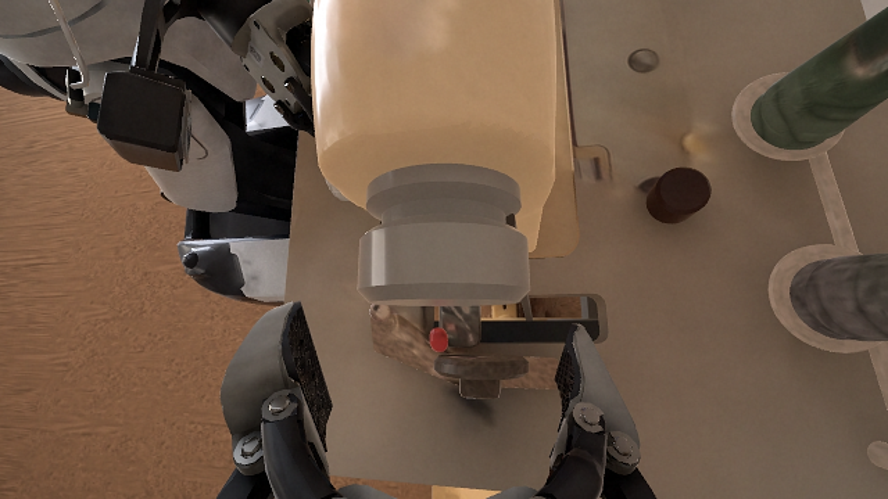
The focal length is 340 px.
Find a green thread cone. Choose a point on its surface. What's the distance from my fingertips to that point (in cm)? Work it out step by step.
Where the fingertips would meet: pixel (439, 316), depth ≈ 15.2 cm
Green thread cone: pixel (808, 117), depth ≈ 23.3 cm
Forward = object depth − fingertip depth = 23.3 − 15.2 = 8.1 cm
Right of the fingertips ≈ 25.0 cm
Down from the fingertips ≈ -12.0 cm
Distance = √(forward² + right² + down²) = √(8.1² + 25.0² + (-12.0)²) = 28.9 cm
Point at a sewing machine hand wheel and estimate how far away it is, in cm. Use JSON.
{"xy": [421, 248], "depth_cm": 11.8}
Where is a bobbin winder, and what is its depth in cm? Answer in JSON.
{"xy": [400, 341], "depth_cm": 31.9}
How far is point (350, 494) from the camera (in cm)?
7.8
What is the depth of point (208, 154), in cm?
53.5
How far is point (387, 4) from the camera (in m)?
0.11
